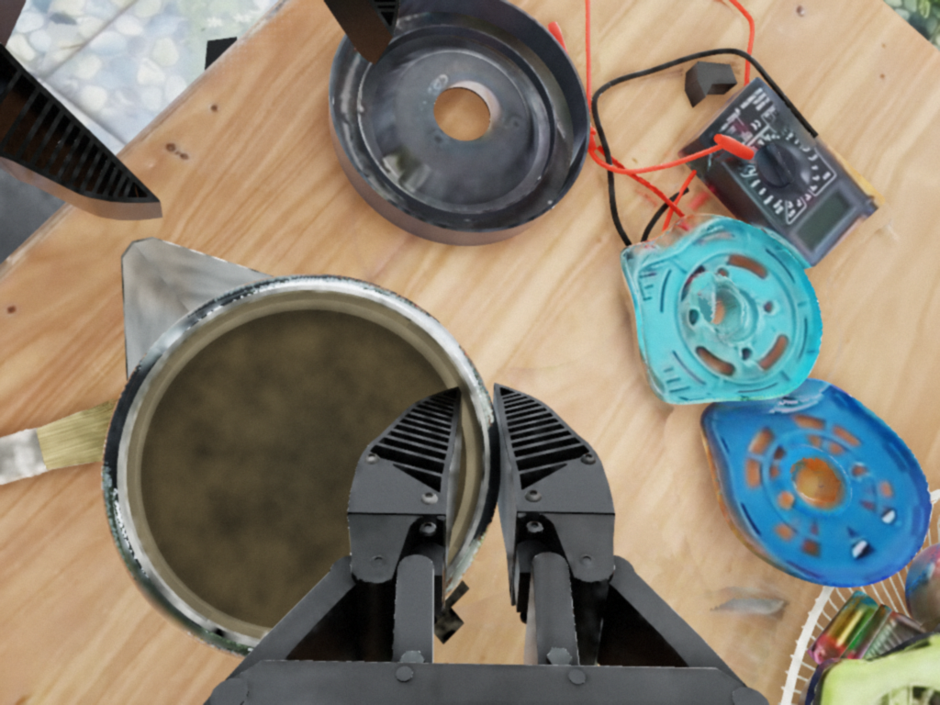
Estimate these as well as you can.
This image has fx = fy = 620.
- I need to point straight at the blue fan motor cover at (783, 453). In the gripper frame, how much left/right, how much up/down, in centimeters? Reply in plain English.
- To center the blue fan motor cover at (783, 453) on the tool axis, the gripper moves 19 cm to the right and 11 cm down.
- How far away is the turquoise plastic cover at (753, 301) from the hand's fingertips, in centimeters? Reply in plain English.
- Right now, the turquoise plastic cover at (753, 301) is 27 cm from the gripper tips.
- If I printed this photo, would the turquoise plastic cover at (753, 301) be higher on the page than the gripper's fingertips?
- Yes.
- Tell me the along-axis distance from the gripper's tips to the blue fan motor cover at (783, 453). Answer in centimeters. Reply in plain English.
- In the pointing direction, the distance still to close between the jaws and the blue fan motor cover at (783, 453) is 14 cm.
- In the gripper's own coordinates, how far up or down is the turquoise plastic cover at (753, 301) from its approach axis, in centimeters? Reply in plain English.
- The up/down offset of the turquoise plastic cover at (753, 301) from the tool axis, in the gripper's own frame, is 3 cm down.
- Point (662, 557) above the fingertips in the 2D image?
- No.
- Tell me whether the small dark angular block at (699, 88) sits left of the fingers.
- no
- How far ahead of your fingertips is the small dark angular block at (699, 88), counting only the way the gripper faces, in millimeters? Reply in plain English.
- In the pointing direction, the distance still to close between the jaws and the small dark angular block at (699, 88) is 283 mm.
